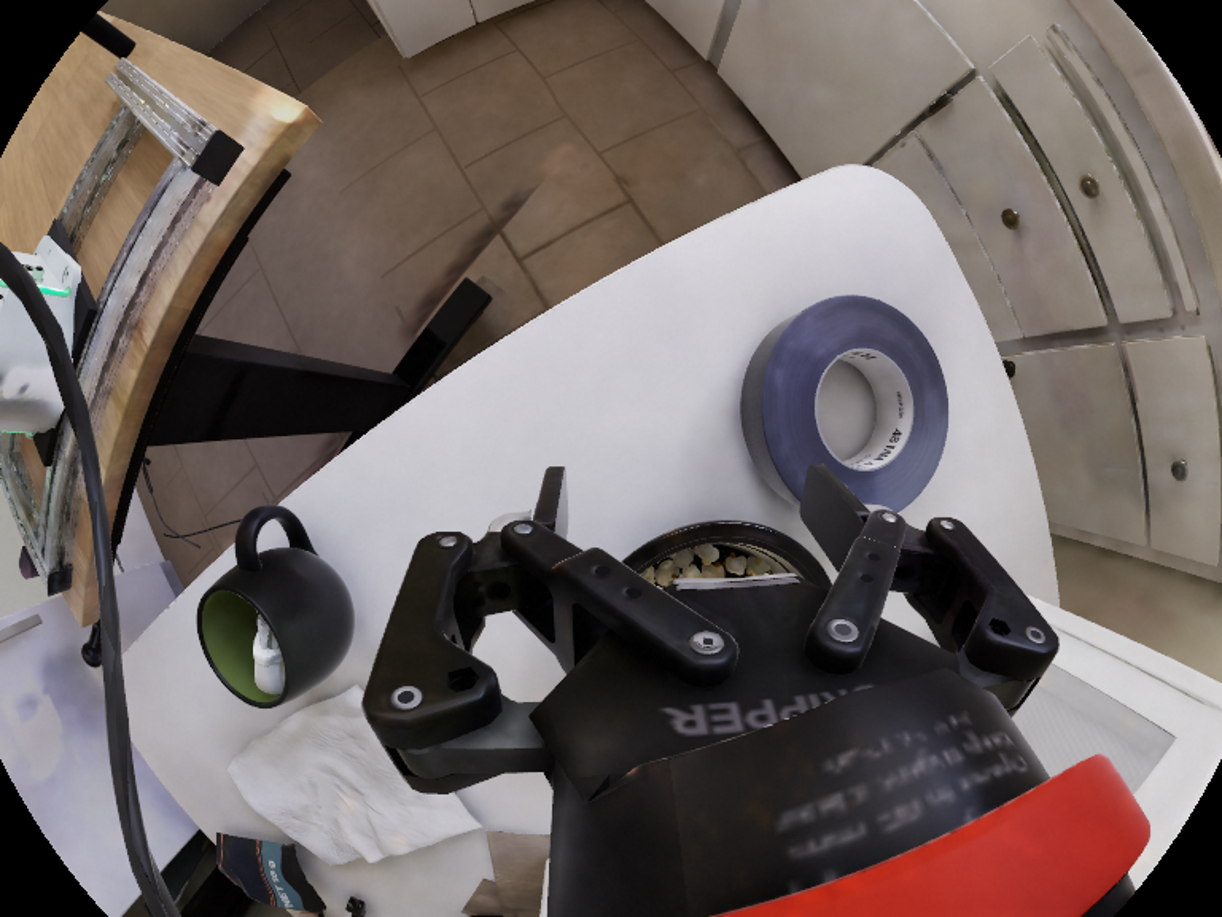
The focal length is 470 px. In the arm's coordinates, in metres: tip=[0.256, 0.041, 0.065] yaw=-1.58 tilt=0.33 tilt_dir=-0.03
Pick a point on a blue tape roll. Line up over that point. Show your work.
Blue tape roll: at (922, 419)
Spot straight below the gripper: (645, 449)
Offset right in the picture ~ 0.194 m
Offset up in the picture ~ 0.024 m
Picture right, in the arm's axes = (cos(yaw), sin(yaw)) = (cos(-1.58), sin(-1.58)) = (-0.009, -1.000)
Picture up, in the arm's axes = (-sin(yaw), cos(yaw)) = (1.000, -0.009)
Move = offset right * picture right + offset up * picture up = 0.194 * (-0.009, -1.000) + 0.024 * (1.000, -0.009) = (0.022, -0.194) m
New position = tip + move = (0.256, 0.041) + (0.022, -0.194) = (0.278, -0.153) m
Distance to move = sqrt(0.022**2 + (-0.194)**2) = 0.195 m
Already lined up (within 0.02 m)? 0.195 >= 0.02, so no
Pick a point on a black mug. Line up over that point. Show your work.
Black mug: at (306, 626)
Spot straight below the gripper: (645, 449)
Offset right in the picture ~ -0.218 m
Offset up in the picture ~ -0.103 m
Picture right, in the arm's axes = (cos(yaw), sin(yaw)) = (cos(-1.58), sin(-1.58)) = (-0.009, -1.000)
Picture up, in the arm's axes = (-sin(yaw), cos(yaw)) = (1.000, -0.009)
Move = offset right * picture right + offset up * picture up = -0.218 * (-0.009, -1.000) + (-0.103) * (1.000, -0.009) = (-0.101, 0.219) m
New position = tip + move = (0.256, 0.041) + (-0.101, 0.219) = (0.155, 0.260) m
Distance to move = sqrt((-0.101)**2 + 0.219**2) = 0.241 m
Already lined up (within 0.02 m)? 0.241 >= 0.02, so no
